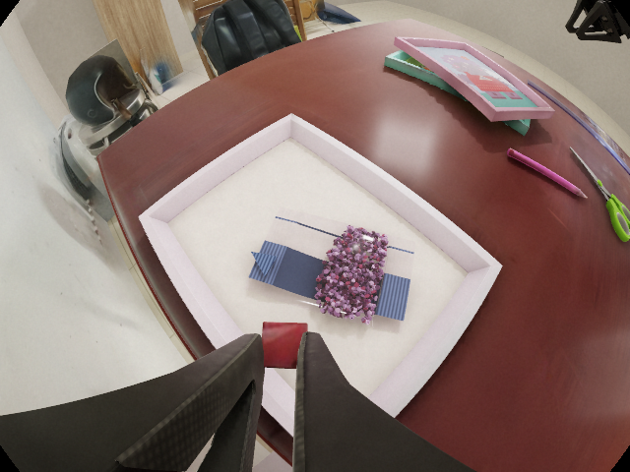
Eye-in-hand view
To center on the green handled scissors, the arm must translate right.
The forward offset of the green handled scissors from the gripper's fingertips along the approach axis is 106 millimetres.
